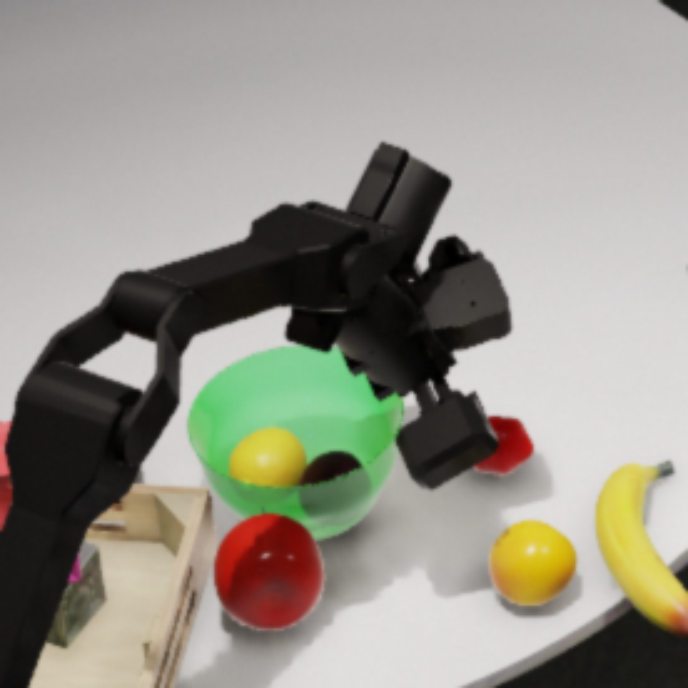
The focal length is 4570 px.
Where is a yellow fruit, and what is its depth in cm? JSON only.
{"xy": [514, 569], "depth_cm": 313.8}
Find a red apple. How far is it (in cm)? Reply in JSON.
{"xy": [250, 564], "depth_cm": 312.0}
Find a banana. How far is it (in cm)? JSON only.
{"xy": [611, 517], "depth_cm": 318.2}
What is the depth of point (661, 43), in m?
3.647
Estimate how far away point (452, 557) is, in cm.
321.3
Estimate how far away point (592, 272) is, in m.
3.438
